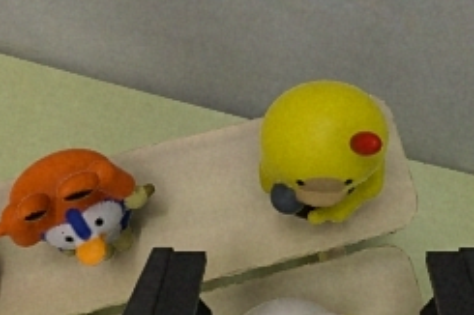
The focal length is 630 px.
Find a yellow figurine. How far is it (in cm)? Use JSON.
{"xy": [339, 169], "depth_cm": 17.5}
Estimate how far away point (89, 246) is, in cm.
18.2
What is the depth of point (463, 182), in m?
0.372
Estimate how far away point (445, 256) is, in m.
0.140
